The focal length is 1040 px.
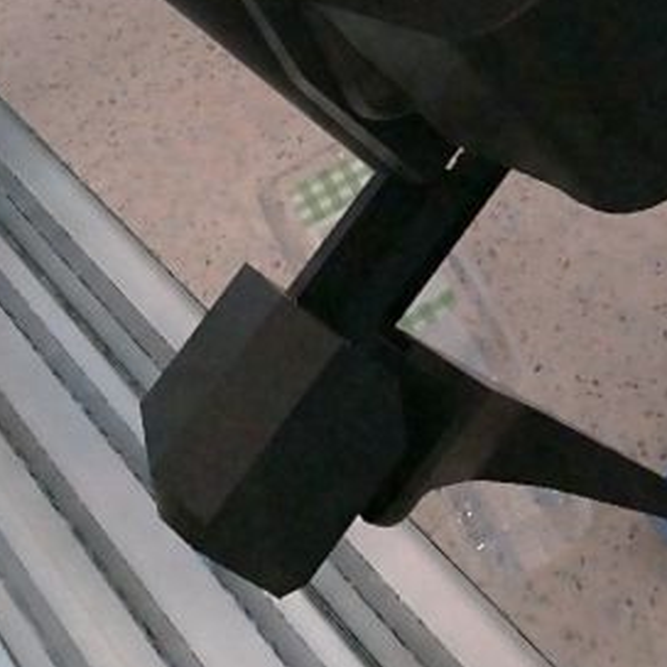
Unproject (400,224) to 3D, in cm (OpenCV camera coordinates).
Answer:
(1.2, -1.8, 17.8)

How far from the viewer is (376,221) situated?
0.579 feet

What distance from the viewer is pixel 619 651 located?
300mm

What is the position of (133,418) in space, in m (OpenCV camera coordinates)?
(-0.075, 0.033, 0.413)

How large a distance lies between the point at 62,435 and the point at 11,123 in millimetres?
204

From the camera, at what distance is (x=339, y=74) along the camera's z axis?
14.1 cm

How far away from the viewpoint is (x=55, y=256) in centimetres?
49.3

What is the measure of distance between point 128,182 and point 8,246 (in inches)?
2.39

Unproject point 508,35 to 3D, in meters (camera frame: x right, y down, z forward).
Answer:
(0.017, -0.028, 0.097)

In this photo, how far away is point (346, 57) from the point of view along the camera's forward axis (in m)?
0.134

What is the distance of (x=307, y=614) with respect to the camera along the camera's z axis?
1.130ft

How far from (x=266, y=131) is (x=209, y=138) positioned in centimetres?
2.7

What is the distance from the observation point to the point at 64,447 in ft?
1.372

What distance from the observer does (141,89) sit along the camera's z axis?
51.3 cm

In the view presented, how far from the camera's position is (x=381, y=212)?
177mm
